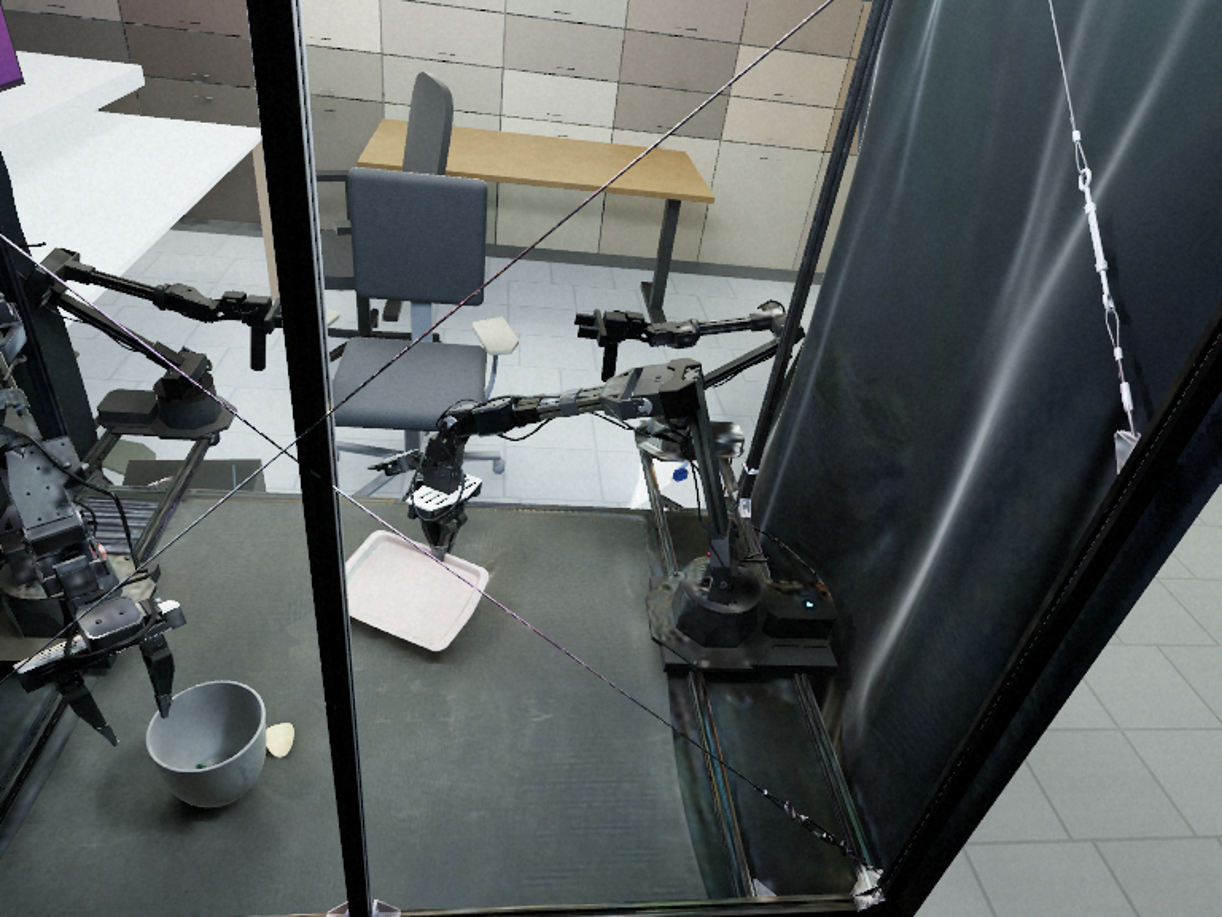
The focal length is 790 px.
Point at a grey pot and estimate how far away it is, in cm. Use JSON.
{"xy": [221, 717], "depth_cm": 98.8}
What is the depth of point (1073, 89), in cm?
77.9
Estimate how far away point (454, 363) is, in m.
2.54
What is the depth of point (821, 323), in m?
1.32
